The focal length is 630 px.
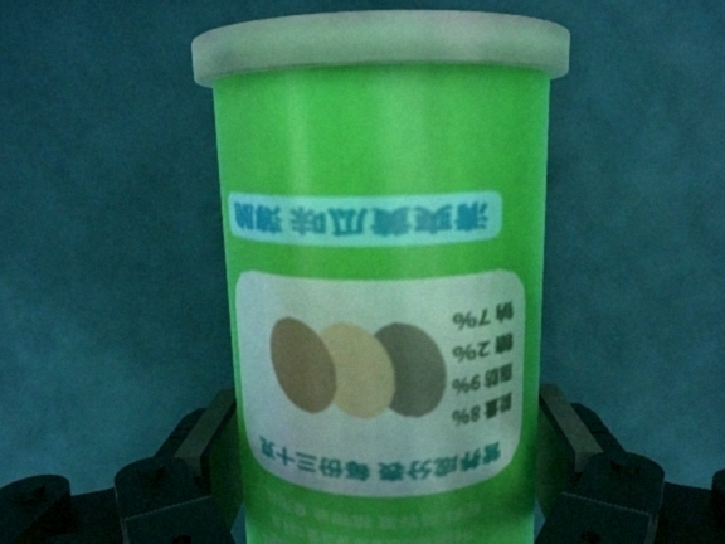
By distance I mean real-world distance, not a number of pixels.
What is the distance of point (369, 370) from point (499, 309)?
0.081ft

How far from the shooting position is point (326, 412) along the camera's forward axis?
106 millimetres

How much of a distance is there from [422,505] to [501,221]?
0.05 m

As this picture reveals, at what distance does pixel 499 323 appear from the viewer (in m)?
0.11

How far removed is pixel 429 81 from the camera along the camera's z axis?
0.307 feet

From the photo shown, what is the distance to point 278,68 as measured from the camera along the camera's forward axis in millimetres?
95

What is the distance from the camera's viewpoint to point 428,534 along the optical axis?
0.11 m

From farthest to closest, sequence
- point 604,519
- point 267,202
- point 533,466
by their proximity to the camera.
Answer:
point 533,466, point 267,202, point 604,519

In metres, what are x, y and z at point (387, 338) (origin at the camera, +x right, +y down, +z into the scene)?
(0.004, 0.011, 0.101)

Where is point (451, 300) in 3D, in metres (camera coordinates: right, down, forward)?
(0.014, 0.005, 0.102)

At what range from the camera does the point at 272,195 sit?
4.04 inches

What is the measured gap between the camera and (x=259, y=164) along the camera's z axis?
10.3cm

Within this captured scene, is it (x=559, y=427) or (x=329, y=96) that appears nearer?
(x=329, y=96)

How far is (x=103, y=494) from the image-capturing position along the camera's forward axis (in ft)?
0.37

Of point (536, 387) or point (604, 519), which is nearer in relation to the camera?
point (604, 519)

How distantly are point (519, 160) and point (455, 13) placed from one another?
0.088ft

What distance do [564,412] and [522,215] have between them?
4.7 cm
